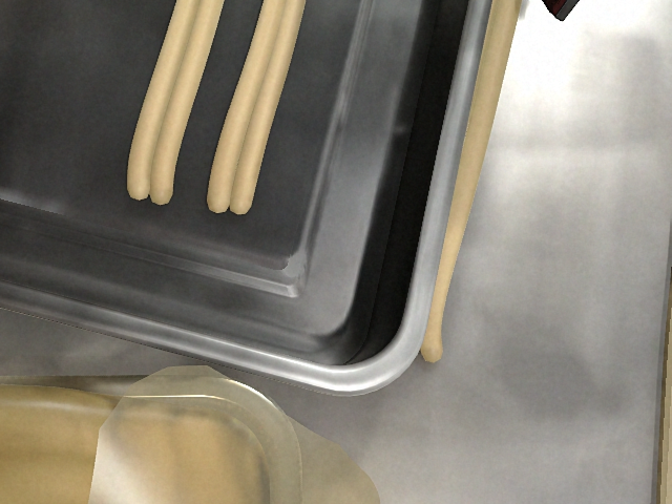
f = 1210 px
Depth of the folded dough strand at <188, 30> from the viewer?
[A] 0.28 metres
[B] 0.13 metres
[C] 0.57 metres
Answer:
C
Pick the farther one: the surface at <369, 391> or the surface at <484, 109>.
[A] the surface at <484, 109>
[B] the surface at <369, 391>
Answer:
A
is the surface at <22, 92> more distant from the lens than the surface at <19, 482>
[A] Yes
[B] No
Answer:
A
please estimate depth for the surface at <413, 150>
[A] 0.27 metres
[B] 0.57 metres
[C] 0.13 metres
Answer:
B
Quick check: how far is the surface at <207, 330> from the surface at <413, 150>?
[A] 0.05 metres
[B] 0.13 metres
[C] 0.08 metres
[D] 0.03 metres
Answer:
B
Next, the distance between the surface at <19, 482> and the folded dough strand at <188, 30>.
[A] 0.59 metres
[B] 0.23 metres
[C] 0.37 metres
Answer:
B
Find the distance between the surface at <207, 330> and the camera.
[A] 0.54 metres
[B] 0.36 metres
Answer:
A
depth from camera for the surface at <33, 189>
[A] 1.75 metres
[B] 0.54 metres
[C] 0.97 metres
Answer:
B
